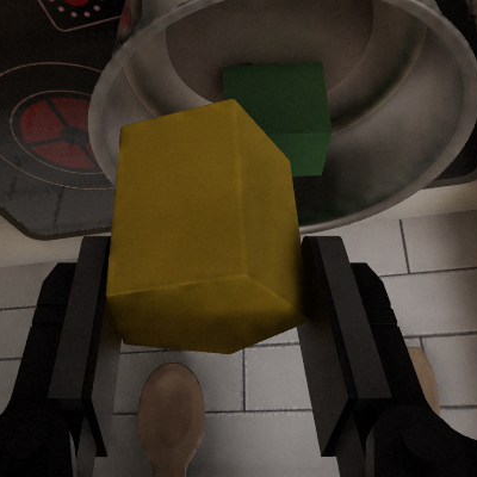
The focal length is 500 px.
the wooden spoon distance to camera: 26.6cm
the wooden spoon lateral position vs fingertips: Left 1.8cm
